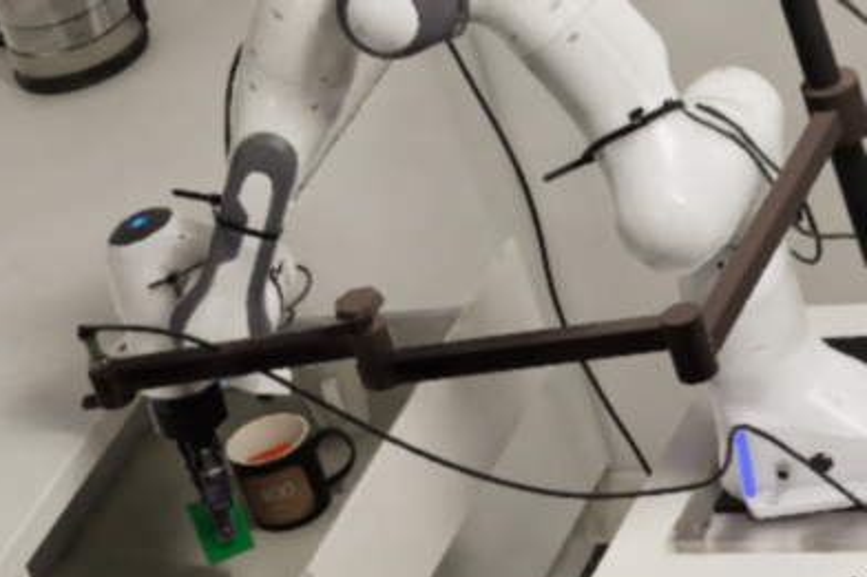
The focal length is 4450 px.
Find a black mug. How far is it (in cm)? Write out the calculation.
Location: (293, 483)
Edges: (241, 488), (353, 442)
Apparent size = √((353 − 241)² + (488 − 442)²) = 121 px
Real size ≈ 12.6 cm
Depth = focal length × real size ÷ apparent size = 4450 × 12.6 ÷ 121 = 463.4 cm
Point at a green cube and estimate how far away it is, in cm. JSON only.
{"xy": [217, 553], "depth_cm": 447.9}
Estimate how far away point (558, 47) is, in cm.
405.5
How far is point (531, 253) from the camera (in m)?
5.457
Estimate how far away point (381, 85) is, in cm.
512.8
